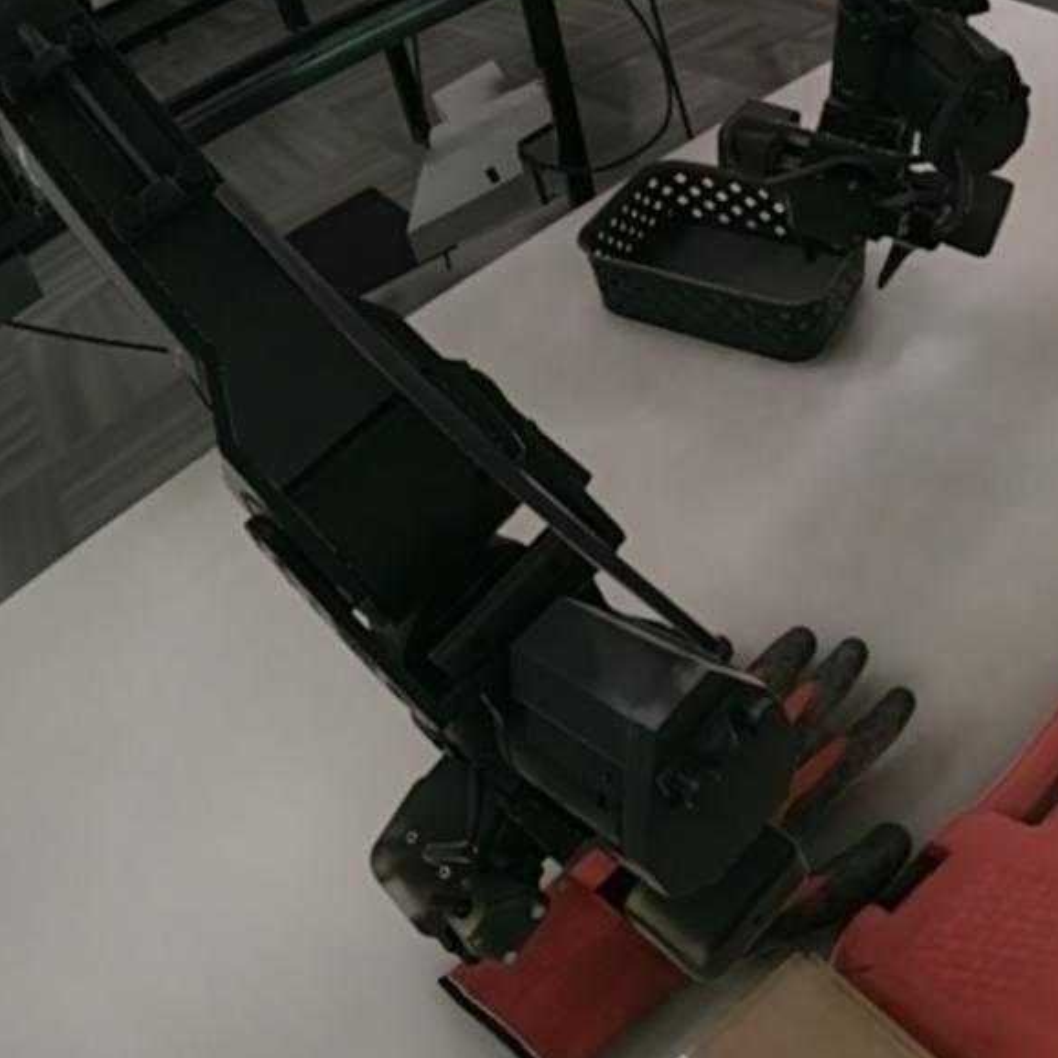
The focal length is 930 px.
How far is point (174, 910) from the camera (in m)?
0.43
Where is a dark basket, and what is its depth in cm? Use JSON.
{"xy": [771, 308], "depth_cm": 59.4}
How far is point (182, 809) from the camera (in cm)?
47.0
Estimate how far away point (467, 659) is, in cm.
22.8
